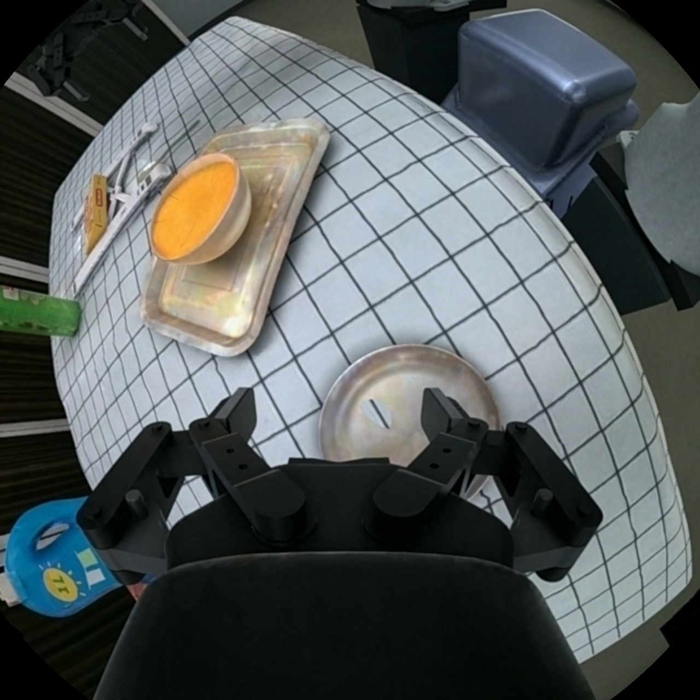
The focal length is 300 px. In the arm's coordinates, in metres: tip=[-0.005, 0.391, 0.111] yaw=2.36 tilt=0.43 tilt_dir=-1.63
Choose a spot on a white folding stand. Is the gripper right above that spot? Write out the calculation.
White folding stand: pixel (106, 239)
Spot straight below the gripper: (369, 389)
Offset right in the picture: about -0.392 m
Offset up in the picture: about 0.205 m
Picture right, in the arm's axes = (cos(yaw), sin(yaw)) = (cos(2.36), sin(2.36)) = (-0.710, 0.704)
Picture up, in the arm's axes = (-sin(yaw), cos(yaw)) = (-0.704, -0.710)
Move = offset right * picture right + offset up * picture up = -0.392 * (-0.710, 0.704) + 0.205 * (-0.704, -0.710) = (0.134, -0.422) m
New position = tip + move = (-0.005, 0.391) + (0.134, -0.422) = (0.129, -0.031) m
Distance to move = sqrt(0.134^2 + (-0.422)^2) = 0.443 m
Lined up (within 0.02 m)? 0.443 >= 0.02, so no
